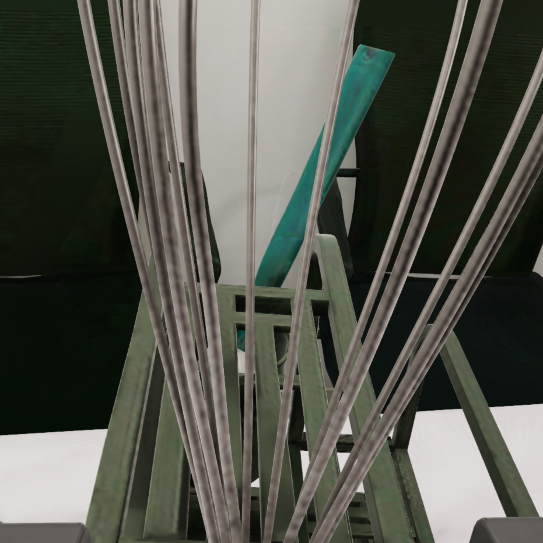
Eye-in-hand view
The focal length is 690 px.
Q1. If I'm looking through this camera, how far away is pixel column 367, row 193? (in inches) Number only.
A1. 49.3

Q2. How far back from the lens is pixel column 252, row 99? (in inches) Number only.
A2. 4.3

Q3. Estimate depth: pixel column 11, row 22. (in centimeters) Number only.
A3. 110.6

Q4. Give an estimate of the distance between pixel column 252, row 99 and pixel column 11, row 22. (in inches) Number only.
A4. 44.6

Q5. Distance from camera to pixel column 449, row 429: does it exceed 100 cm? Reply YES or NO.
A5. NO

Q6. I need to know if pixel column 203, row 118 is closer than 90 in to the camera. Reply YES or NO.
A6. YES

